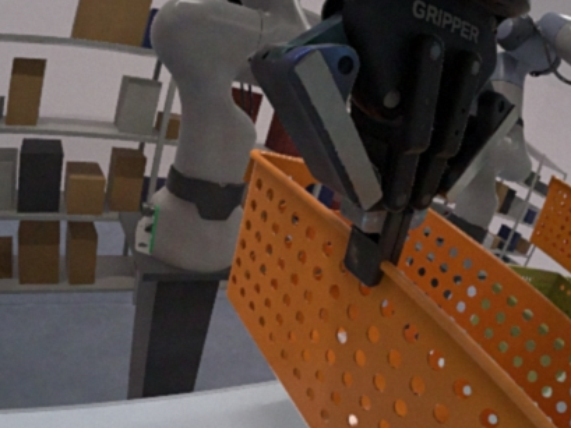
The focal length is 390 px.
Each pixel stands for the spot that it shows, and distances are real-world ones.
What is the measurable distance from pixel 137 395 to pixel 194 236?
399 millimetres

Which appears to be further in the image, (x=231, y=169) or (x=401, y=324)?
(x=231, y=169)

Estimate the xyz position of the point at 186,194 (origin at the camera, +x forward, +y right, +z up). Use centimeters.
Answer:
(52.8, -13.5, 2.9)

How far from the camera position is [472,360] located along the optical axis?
12.4cm

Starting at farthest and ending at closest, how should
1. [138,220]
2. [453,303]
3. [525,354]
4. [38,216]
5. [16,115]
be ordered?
[38,216]
[16,115]
[138,220]
[453,303]
[525,354]

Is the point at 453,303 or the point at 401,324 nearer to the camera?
the point at 401,324

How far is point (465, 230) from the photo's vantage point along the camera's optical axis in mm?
954

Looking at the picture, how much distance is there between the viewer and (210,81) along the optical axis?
0.475m

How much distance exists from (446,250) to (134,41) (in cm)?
175.2

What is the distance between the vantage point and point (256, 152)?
0.263 metres

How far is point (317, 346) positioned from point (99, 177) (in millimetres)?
1833

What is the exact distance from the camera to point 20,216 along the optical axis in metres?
1.568

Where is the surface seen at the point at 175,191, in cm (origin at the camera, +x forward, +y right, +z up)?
(53.6, -15.3, 3.4)

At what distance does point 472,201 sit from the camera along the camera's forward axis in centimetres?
94.2

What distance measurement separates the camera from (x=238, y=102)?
205.1 cm

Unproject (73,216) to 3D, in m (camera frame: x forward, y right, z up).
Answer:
(1.718, -1.023, 0.020)

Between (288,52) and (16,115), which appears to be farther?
(16,115)

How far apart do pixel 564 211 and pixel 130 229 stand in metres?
0.697

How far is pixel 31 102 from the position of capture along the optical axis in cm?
148.6

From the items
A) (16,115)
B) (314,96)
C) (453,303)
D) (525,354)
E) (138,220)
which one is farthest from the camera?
(16,115)

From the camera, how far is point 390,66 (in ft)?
0.395

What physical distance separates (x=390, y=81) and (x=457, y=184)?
61 millimetres

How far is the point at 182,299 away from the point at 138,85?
1440 mm
